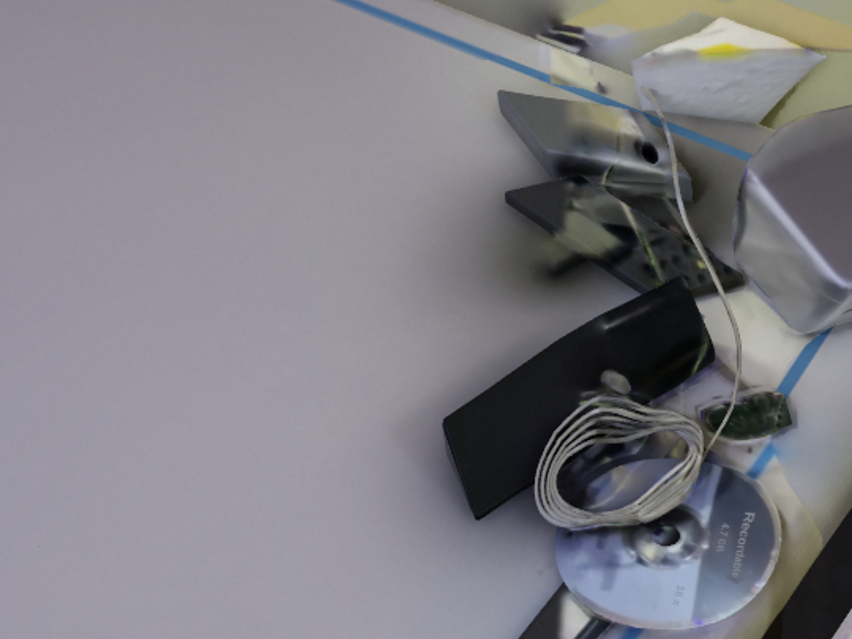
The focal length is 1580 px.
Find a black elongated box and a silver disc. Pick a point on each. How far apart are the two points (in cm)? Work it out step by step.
Black elongated box: at (508, 455), depth: about 90.9 cm
Silver disc: at (739, 562), depth: about 84.6 cm
Difference across the image: about 13.7 cm
Depth difference = 90.9 - 84.6 = 6.3 cm
Distance = sqrt(difference across the image^2 + depth difference^2) = sqrt(13.7^2 + 6.3^2) = 15.1 cm
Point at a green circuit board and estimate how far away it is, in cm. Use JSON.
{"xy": [759, 418], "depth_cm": 92.9}
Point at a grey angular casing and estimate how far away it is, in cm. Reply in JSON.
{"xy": [581, 139], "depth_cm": 109.2}
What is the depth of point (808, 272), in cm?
93.6
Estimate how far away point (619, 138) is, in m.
1.092
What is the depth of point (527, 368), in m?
0.928
